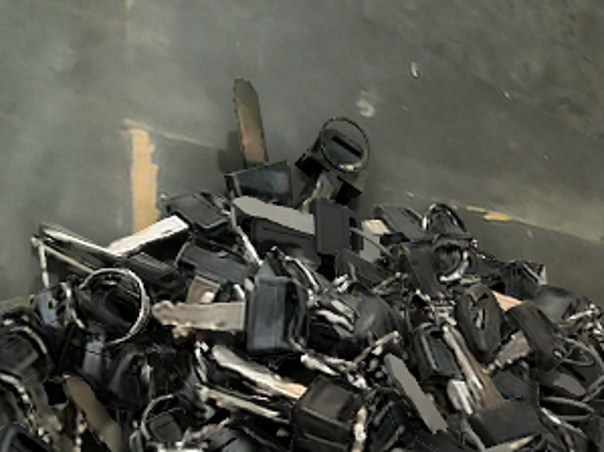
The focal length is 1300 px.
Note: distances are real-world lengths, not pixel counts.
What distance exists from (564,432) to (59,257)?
0.594ft

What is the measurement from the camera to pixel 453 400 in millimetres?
420

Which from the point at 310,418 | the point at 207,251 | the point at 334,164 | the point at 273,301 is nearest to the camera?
the point at 310,418

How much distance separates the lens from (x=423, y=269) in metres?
0.481

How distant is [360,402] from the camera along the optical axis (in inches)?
15.59

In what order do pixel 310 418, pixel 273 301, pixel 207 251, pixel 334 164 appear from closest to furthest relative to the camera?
1. pixel 310 418
2. pixel 273 301
3. pixel 207 251
4. pixel 334 164

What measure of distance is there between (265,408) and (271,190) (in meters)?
0.111

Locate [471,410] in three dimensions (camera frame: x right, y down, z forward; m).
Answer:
(0.055, 0.060, 0.422)

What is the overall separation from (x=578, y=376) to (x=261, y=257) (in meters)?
0.140

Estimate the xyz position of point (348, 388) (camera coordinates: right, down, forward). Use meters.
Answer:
(0.014, 0.050, 0.398)

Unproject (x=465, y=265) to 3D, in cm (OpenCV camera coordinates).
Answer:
(6.2, 1.5, 49.7)

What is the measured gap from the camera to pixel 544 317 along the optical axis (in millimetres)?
475

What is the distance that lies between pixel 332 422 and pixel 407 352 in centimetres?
6.0

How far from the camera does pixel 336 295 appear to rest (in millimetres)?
411

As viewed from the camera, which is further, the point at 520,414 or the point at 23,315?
the point at 520,414

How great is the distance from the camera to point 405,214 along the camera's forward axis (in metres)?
0.510

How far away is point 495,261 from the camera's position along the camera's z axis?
0.511 m

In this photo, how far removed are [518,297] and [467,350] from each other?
0.075m

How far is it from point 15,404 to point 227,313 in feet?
0.237

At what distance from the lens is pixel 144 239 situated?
44.5 centimetres

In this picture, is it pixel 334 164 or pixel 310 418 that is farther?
pixel 334 164

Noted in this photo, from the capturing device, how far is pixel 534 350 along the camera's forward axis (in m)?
0.458

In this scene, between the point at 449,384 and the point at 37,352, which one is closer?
the point at 37,352
